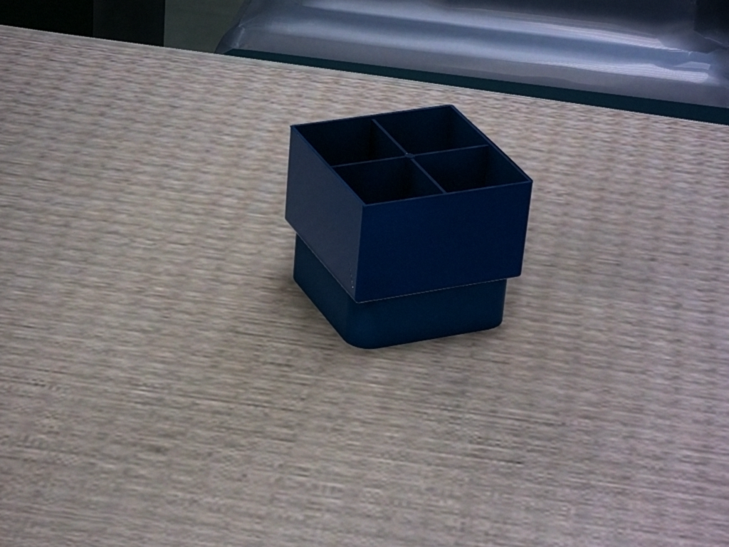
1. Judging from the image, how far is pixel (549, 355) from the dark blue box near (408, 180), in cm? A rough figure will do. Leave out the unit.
8
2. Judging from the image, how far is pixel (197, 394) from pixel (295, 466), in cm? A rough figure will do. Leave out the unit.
5
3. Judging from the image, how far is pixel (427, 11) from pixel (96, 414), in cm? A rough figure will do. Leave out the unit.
46
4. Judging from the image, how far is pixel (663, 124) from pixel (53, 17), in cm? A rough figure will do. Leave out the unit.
34
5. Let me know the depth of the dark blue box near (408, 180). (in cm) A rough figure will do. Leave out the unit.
87
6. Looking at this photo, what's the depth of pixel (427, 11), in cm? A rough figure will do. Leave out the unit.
123
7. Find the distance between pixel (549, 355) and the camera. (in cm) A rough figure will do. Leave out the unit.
87
